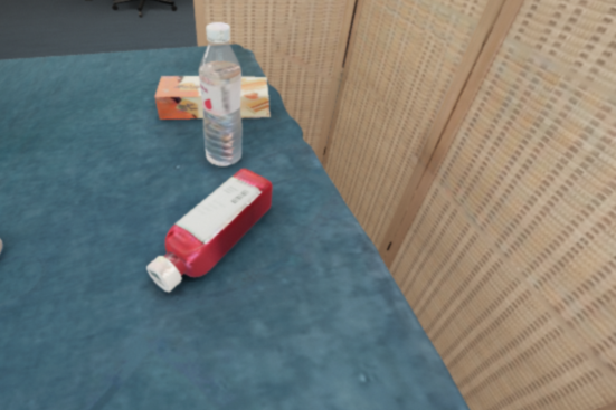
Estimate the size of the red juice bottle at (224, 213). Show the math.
True span: about 16.7 cm
Opposite edges: (174, 264), (262, 176)
Span in pixels = sqrt((262 - 174)^2 + (264 - 176)^2) = 124 px
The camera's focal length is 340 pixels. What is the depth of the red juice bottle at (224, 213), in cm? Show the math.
Distance = focal length * true span / span in pixels = 340 * 16.7 / 124 = 45.8 cm
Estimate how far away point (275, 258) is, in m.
0.45
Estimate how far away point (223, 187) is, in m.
0.46
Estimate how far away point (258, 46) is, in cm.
110.5
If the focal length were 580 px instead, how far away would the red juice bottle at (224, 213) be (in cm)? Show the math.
Distance = focal length * true span / span in pixels = 580 * 16.7 / 124 = 78.1 cm
